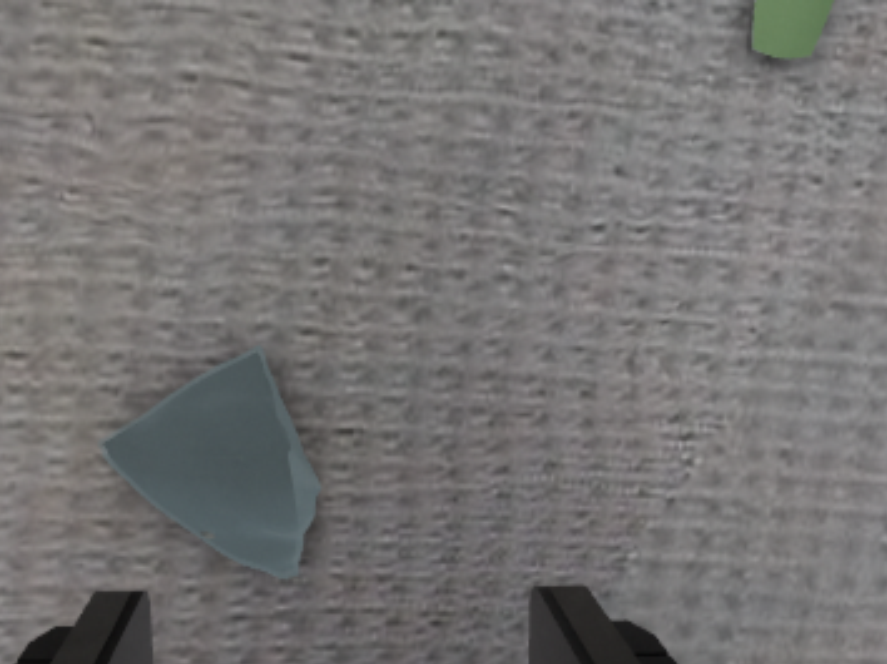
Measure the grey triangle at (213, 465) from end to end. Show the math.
Actual span ≈ 4.9 cm
Edge pixels: (176, 391), (266, 571)
Span in the image = √((266 − 176)² + (571 − 391)²) = 201 px
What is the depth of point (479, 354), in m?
0.276
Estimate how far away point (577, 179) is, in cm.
27.4
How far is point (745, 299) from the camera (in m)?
0.285
